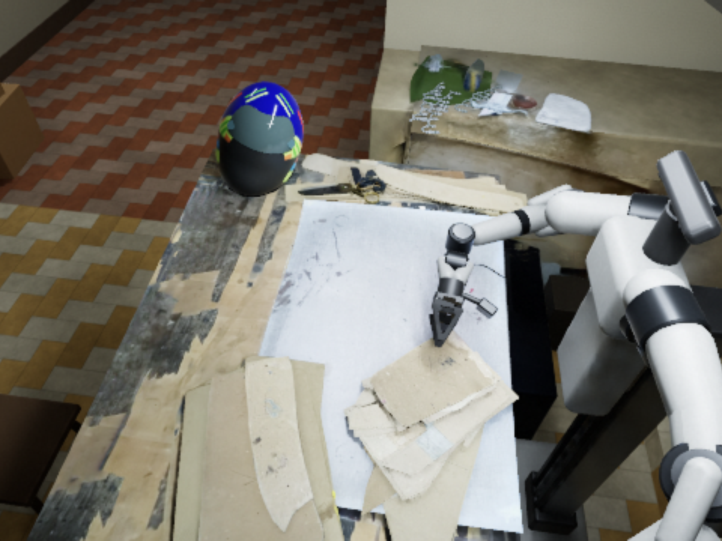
Compared with the large tan sheet at (x=310, y=420), is the folded white cloth at (x=560, y=111) closer to the camera? -> no
I'd like to know the distance between the folded white cloth at (x=560, y=111) and the large tan sheet at (x=310, y=420). [m] -> 1.32 m
What's the distance from my viewpoint to the colorful helmet at (x=260, y=120) (m)? -> 1.47 m
How far apart, point to point, are pixel (x=101, y=353) and the colorful helmet at (x=260, y=120) (m)? -> 1.40 m
In this photo, does pixel (x=522, y=253) lie less than 4 m from the point the shot was taken from? -> yes
From the camera's point of view, is pixel (x=685, y=307) or pixel (x=26, y=358) farther away? -> pixel (x=26, y=358)
From the camera, how far is pixel (x=218, y=307) (m)? -> 1.34 m
